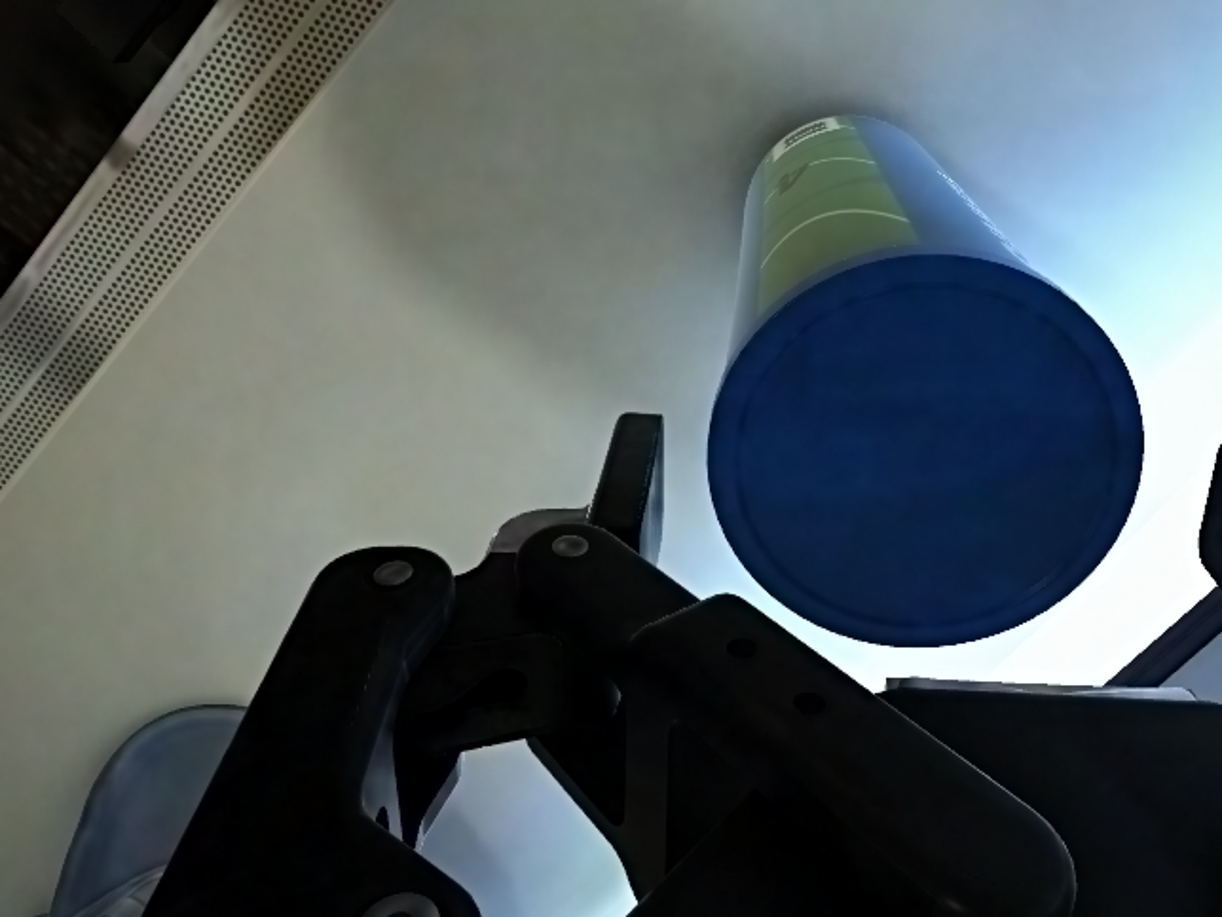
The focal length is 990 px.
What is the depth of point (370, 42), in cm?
35.7
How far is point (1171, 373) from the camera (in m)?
0.388
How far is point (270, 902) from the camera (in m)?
0.068
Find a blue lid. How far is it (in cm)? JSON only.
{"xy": [959, 477], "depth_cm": 17.4}
